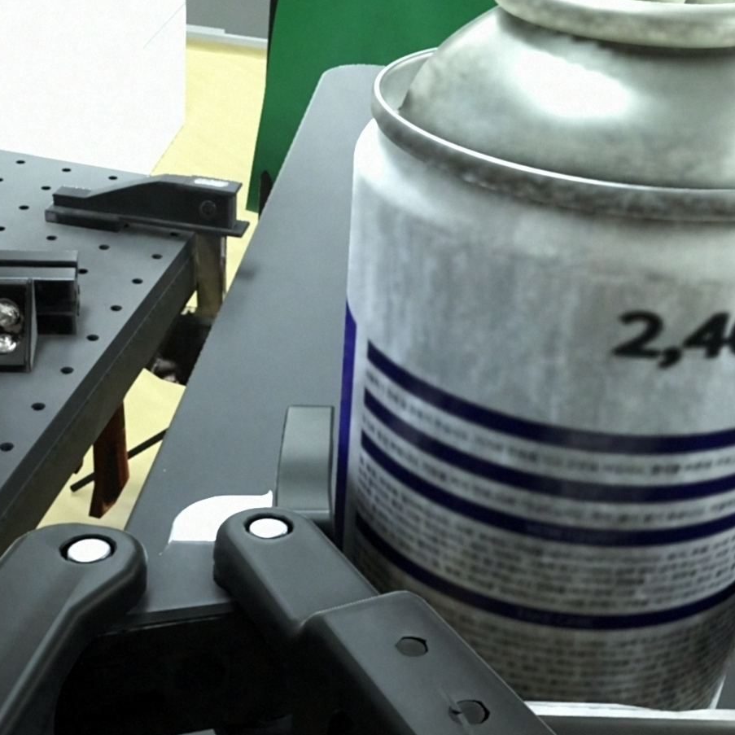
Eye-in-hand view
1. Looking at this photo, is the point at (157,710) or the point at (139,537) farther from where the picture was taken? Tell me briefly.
The point at (139,537) is deeper.
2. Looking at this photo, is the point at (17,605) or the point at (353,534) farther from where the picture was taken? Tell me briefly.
The point at (353,534) is deeper.
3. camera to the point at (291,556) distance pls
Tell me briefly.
Approximately 4.4 inches.
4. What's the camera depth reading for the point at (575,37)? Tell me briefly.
4.4 inches or so.
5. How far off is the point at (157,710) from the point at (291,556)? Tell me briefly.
0.9 inches or so.
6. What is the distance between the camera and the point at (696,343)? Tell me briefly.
Maybe 4.2 inches.
